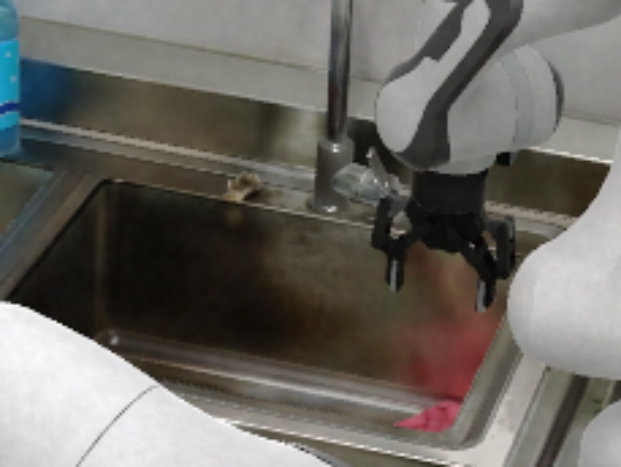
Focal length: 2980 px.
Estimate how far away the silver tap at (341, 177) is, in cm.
353.3
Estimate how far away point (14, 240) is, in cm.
321.2
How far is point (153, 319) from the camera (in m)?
3.451
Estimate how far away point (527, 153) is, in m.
3.358
